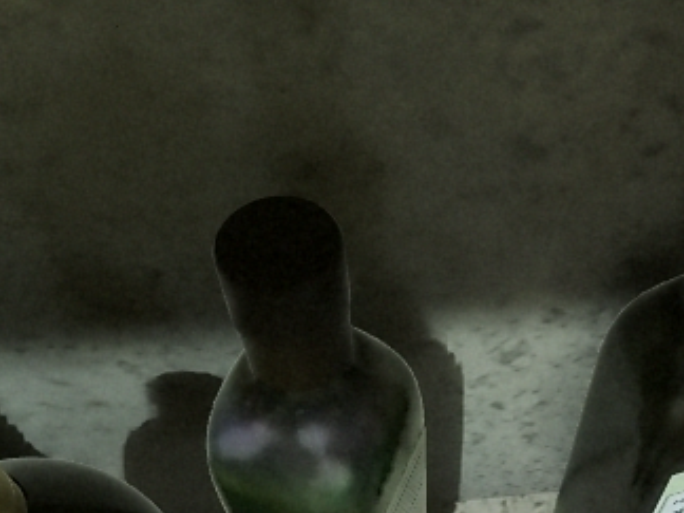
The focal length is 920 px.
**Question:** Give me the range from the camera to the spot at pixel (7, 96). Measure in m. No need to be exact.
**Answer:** It's about 0.25 metres away.

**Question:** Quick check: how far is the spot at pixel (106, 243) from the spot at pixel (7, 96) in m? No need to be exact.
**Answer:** roughly 0.06 metres

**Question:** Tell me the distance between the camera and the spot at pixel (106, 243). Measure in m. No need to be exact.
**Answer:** I'd estimate 0.29 metres.

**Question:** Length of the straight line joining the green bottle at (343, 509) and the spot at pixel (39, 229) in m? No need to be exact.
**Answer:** About 0.12 metres.

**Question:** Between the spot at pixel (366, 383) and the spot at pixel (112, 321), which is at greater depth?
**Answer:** The spot at pixel (112, 321).

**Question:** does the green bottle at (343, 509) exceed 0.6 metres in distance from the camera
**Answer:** no

